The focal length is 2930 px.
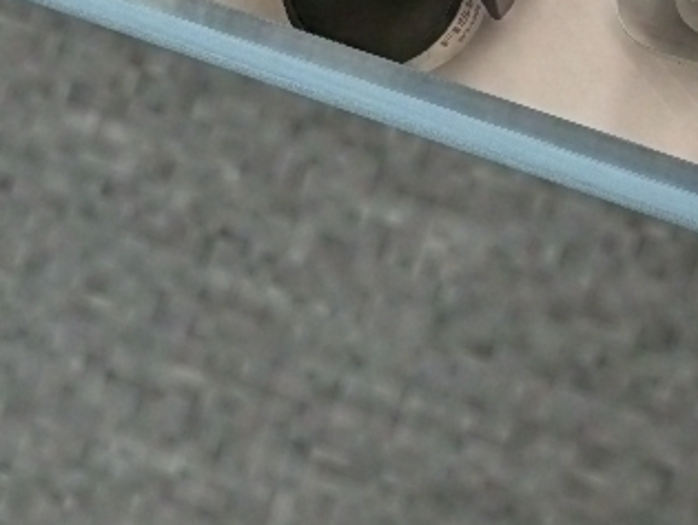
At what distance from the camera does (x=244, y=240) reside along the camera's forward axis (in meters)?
1.514

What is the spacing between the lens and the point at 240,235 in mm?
1515

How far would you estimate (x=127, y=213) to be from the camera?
5.034 feet

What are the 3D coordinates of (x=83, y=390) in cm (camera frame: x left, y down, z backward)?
(14.0, 6.8, -153.5)

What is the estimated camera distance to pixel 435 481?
1.475 meters

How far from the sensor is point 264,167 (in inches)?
59.58

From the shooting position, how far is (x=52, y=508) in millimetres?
1536

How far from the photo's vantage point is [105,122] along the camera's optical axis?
5.057ft

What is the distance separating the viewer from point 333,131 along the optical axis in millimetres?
1503

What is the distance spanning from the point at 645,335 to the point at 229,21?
0.794 m

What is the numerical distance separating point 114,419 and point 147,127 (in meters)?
0.154

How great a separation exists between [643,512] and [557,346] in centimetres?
9.2

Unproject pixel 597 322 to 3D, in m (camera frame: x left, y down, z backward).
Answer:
(-0.123, 0.030, -1.456)

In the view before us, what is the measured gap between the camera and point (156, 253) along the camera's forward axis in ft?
5.013

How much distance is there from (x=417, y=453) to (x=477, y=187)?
0.137 metres

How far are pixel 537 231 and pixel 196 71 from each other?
0.202 m

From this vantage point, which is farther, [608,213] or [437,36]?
[608,213]

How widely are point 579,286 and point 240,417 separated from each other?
7.46 inches

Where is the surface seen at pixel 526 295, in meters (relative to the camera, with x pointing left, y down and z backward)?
(-0.088, 0.017, -1.468)
